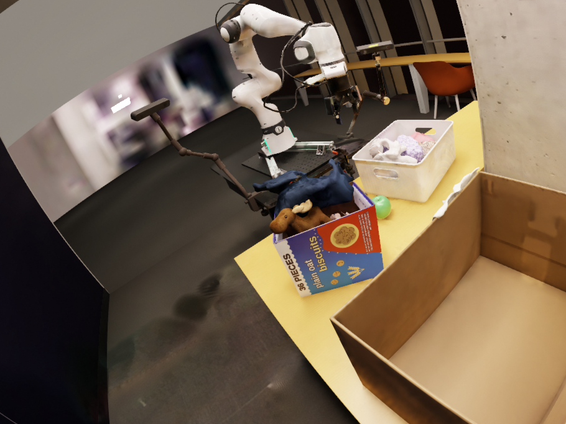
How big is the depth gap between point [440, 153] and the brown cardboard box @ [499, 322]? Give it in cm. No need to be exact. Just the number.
47

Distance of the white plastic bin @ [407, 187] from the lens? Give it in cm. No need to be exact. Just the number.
98

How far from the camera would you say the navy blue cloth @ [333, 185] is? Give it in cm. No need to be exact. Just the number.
77

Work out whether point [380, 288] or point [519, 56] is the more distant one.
point [519, 56]

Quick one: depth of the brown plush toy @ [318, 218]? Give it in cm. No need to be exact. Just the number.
79

